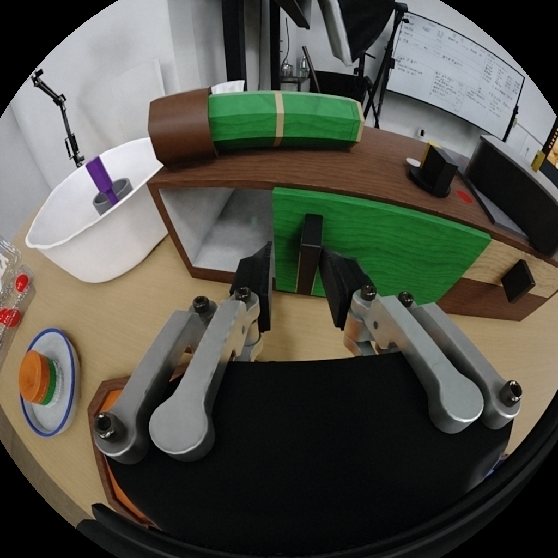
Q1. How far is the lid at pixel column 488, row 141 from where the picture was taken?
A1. Looks like 91 mm.

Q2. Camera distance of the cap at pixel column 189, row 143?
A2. About 104 mm from the camera.

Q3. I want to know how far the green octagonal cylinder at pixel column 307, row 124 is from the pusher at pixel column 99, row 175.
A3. It comes to 209 mm.

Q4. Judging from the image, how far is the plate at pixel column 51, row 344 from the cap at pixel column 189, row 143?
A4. It's about 276 mm.

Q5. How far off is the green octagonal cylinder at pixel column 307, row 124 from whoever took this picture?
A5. Roughly 112 mm from the viewpoint.

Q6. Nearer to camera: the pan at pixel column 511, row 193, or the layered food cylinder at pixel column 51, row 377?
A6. It's the pan.

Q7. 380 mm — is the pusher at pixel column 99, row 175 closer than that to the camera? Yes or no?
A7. Yes

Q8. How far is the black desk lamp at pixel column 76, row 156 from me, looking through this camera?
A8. I'd say 339 mm.

